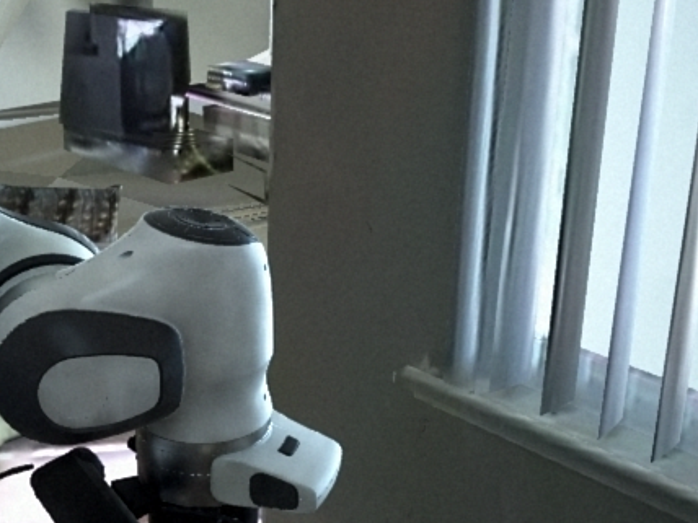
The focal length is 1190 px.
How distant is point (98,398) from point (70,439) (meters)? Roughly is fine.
about 0.03 meters
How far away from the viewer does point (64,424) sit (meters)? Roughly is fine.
about 0.66 meters
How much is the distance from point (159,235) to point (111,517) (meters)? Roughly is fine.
about 0.18 meters
